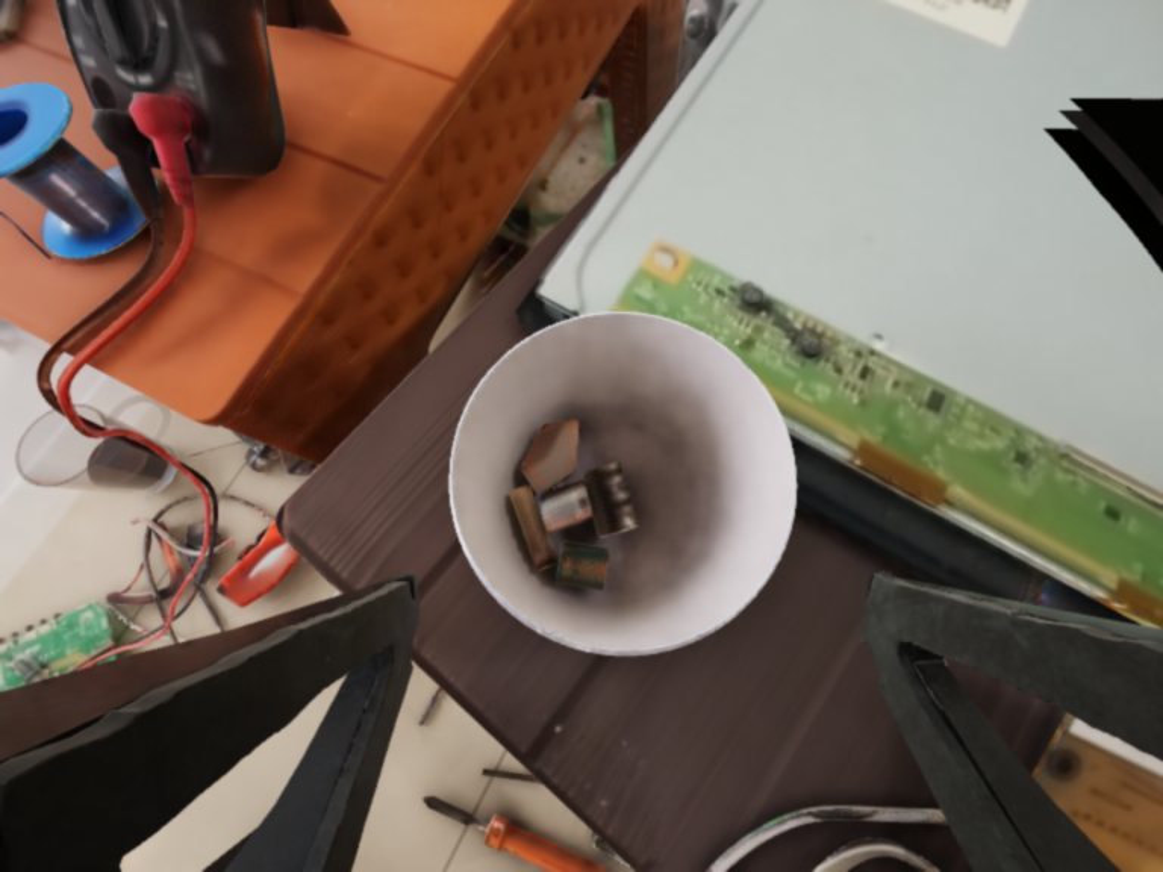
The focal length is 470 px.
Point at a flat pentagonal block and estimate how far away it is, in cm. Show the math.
Pixel: (556, 438)
Edges: (525, 457), (576, 457)
Size in pixels = 576 - 525 = 51 px
True size ≈ 1.6 cm
Depth = focal length * true size / size in pixels = 470 * 1.6 / 51 = 14.7 cm
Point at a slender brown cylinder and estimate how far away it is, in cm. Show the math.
Pixel: (539, 545)
Edges: (519, 487), (548, 567)
Size in pixels = sqrt((548 - 519)^2 + (567 - 487)^2) = 85 px
True size ≈ 2.6 cm
Depth = focal length * true size / size in pixels = 470 * 2.6 / 85 = 14.4 cm
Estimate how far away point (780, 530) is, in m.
0.104
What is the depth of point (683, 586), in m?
0.141
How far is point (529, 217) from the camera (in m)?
0.602
